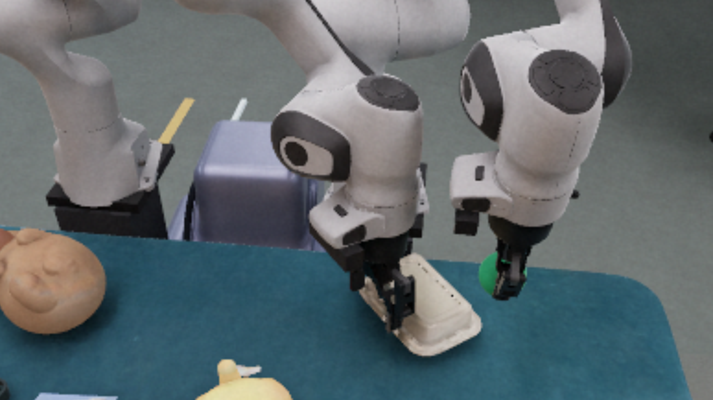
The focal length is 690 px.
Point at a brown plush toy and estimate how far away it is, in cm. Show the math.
Location: (6, 266)
Opposite edges: (24, 329), (48, 232)
Span in the image = √((48 − 24)² + (329 − 232)²) = 100 px
Actual span ≈ 14.1 cm
Distance = focal length × actual span ÷ span in the image = 690 × 14.1 ÷ 100 = 97.3 cm
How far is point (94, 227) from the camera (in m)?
1.25
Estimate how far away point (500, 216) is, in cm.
76.1
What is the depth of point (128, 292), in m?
1.07
